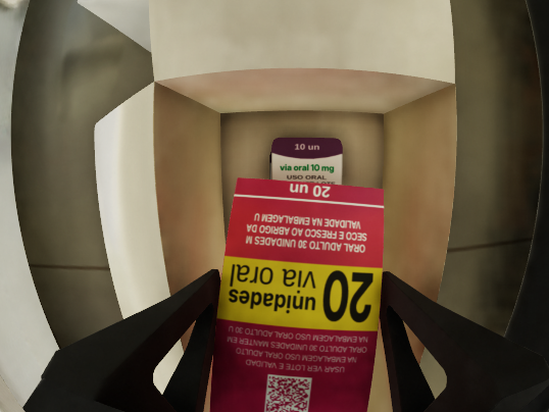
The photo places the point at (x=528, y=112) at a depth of 0.146 meters.
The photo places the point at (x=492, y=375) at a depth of 0.034 meters.
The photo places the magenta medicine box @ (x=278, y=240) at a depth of 0.112 meters.
